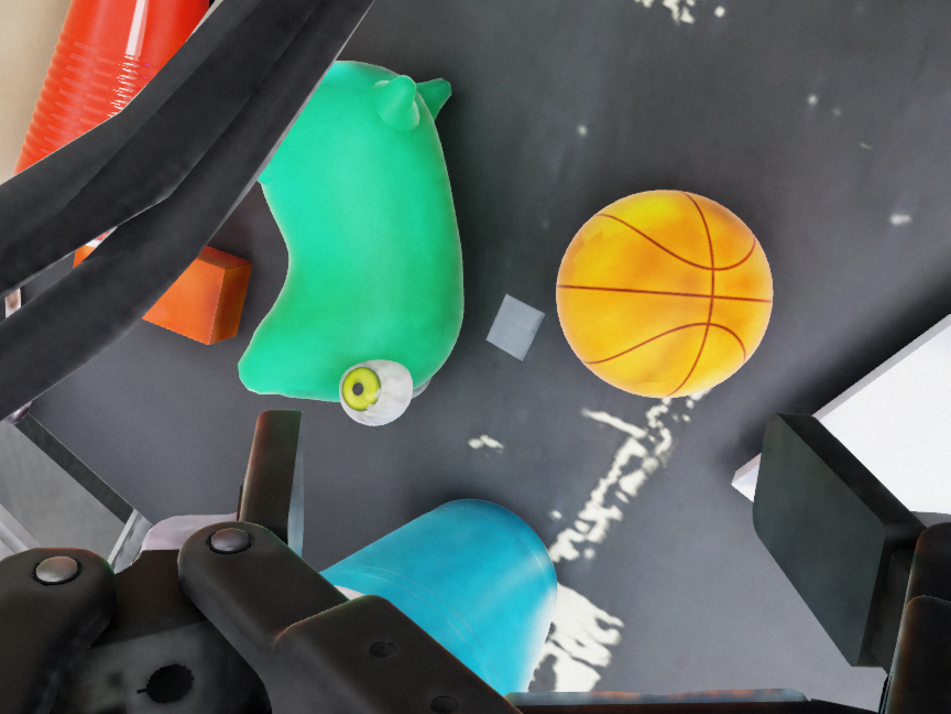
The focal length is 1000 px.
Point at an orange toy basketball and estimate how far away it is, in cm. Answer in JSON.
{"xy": [662, 284], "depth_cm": 27.3}
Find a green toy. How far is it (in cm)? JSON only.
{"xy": [336, 316], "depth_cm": 32.2}
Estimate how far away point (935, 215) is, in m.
0.29
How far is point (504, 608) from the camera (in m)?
0.31
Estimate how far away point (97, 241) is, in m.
0.35
